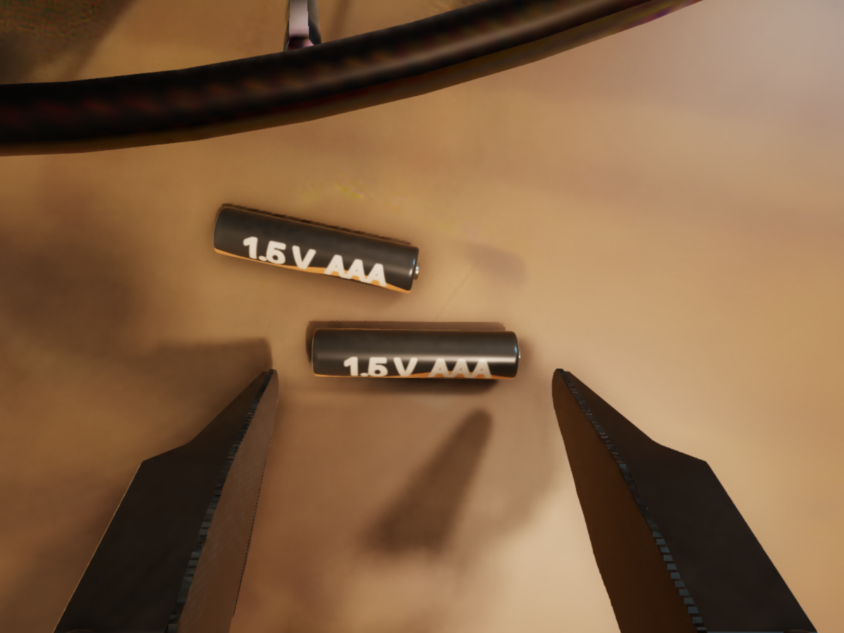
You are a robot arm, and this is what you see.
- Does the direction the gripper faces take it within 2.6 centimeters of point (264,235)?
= No
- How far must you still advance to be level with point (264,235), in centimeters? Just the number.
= 1.7
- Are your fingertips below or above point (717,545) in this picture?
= Above
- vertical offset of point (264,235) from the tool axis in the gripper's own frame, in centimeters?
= 2.4 up
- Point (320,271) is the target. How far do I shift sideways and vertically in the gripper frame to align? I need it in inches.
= 0.8 to the left; 0.6 up
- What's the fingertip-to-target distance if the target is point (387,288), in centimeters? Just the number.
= 2.1
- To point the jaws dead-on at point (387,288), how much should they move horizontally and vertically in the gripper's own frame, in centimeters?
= 0.6 to the left; 1.2 up
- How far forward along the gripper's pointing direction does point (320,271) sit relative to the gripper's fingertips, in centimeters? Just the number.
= 1.6
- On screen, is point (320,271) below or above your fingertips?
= Above
